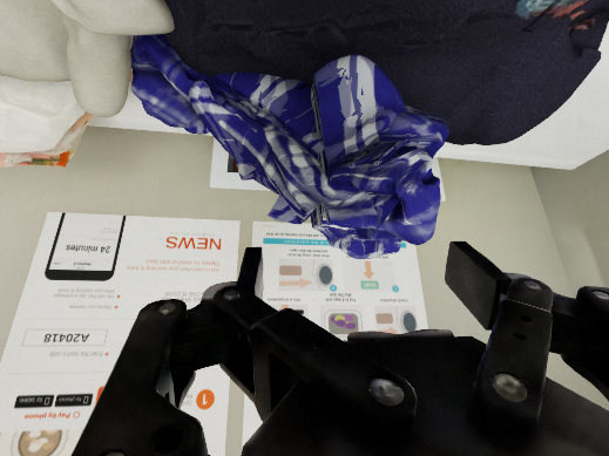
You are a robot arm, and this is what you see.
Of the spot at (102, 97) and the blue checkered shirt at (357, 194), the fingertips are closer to the blue checkered shirt.
